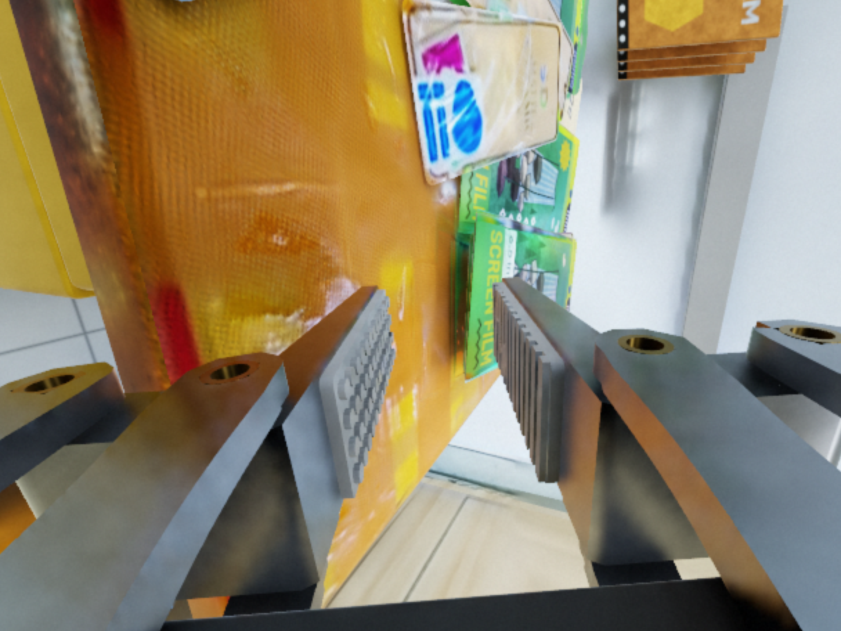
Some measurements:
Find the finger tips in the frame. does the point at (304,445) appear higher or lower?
Lower.
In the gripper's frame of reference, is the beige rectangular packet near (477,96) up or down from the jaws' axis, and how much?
87 millimetres up.
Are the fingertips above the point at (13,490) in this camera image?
Yes.
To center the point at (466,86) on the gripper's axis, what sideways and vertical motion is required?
15 millimetres to the right, 89 millimetres up.
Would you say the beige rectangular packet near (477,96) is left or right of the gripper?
Right.
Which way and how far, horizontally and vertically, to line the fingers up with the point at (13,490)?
263 millimetres to the left, 135 millimetres down.
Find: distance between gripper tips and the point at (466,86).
155 millimetres.
